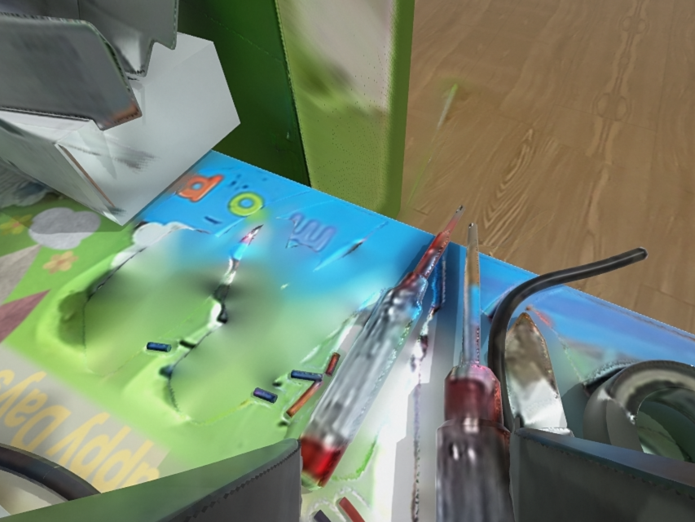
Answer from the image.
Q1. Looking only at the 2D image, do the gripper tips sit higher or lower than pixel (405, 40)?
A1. In the 2D image, the gripper tips appear lower than pixel (405, 40).

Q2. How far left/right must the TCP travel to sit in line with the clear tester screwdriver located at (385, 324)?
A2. 0.3 centimeters left to line up with the clear tester screwdriver located at (385, 324).

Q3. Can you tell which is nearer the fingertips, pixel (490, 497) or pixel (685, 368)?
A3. That would be pixel (490, 497).

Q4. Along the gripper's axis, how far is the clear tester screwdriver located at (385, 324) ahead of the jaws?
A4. About 7.2 centimeters along the axis.

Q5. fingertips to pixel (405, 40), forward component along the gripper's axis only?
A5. About 30.8 centimeters.

